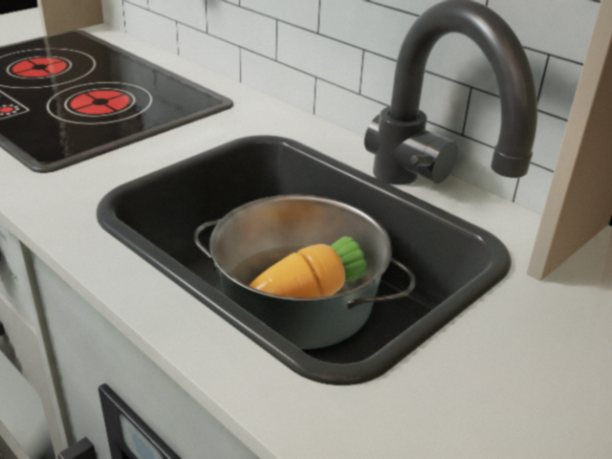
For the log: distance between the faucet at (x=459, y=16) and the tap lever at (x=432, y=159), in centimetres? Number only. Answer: 10.3
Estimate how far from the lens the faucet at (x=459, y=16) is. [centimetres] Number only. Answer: 40.2
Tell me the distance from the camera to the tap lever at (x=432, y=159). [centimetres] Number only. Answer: 47.2
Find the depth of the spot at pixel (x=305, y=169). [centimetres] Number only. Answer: 53.9
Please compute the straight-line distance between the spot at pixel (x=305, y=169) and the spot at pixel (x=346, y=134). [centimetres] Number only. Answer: 5.9
